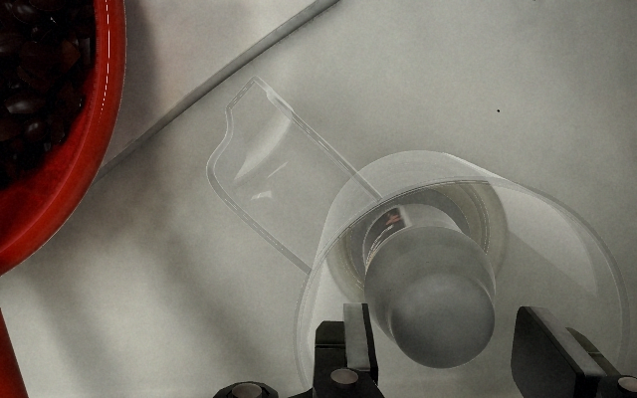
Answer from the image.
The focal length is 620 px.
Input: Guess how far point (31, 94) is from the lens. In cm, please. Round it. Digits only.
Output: 20
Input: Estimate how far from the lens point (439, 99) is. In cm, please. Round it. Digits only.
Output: 22
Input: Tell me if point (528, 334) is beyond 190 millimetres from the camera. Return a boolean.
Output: False
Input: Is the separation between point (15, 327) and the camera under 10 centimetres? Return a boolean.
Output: False
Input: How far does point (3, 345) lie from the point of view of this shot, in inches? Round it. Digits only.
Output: 6
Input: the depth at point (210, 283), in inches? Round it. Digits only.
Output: 9
